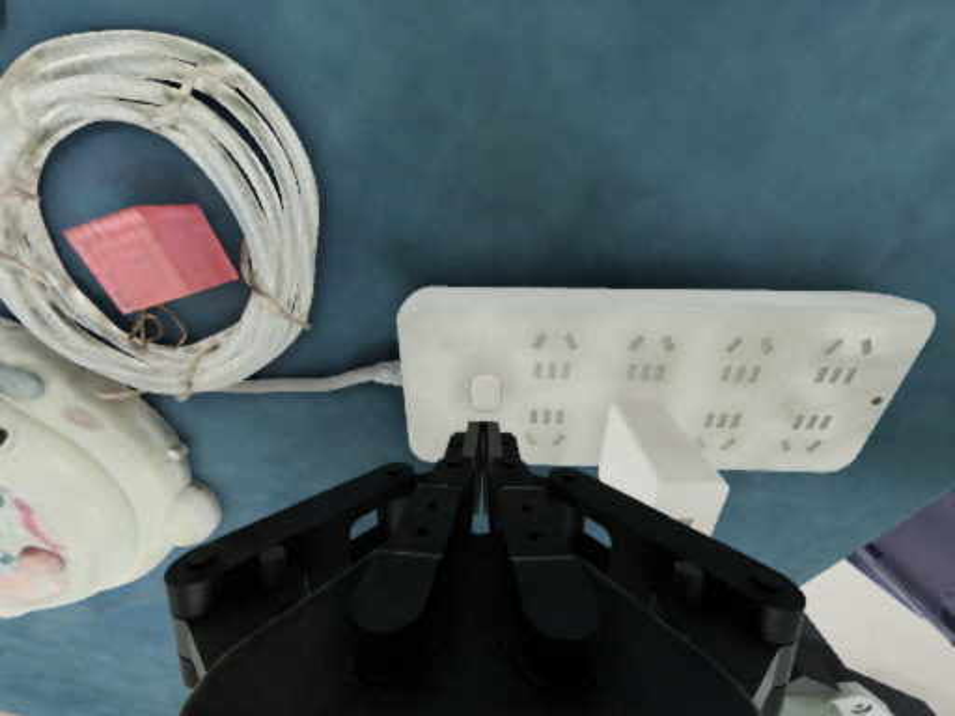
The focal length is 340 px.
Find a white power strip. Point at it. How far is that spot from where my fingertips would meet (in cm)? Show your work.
Where the fingertips would meet: pixel (483, 449), depth ≈ 15.0 cm
White power strip: pixel (704, 344), depth ≈ 15.2 cm
Ahead = object depth − fingertip depth = 15.2 − 15.0 = 0.2 cm
Right of the fingertips ≈ 9.8 cm
Down from the fingertips ≈ -4.6 cm
Distance = √(ahead² + right² + down²) = √(0.2² + 9.8² + (-4.6)²) = 10.8 cm
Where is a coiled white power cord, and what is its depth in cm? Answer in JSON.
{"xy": [49, 105], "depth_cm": 13.0}
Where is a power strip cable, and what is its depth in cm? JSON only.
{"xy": [359, 377], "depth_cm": 18.1}
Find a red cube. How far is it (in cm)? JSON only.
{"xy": [168, 263], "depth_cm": 14.2}
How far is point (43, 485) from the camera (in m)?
0.184
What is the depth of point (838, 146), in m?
0.144
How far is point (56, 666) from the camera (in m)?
0.359
